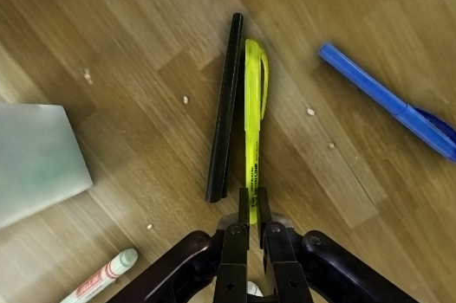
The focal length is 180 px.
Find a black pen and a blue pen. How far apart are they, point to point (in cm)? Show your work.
Black pen: pixel (226, 98), depth ≈ 13.1 cm
Blue pen: pixel (377, 92), depth ≈ 13.2 cm
Offset in the image plane ≈ 10.8 cm
Depth offset = 13.2 - 13.1 = 0.1 cm
Distance = √(offset in the image plane² + depth offset²) = √(10.8² + 0.1²) = 10.8 cm
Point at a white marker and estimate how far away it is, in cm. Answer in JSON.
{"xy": [112, 271], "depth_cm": 14.8}
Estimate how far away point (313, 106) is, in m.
0.143
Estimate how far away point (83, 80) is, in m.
0.140
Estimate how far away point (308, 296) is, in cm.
6.6
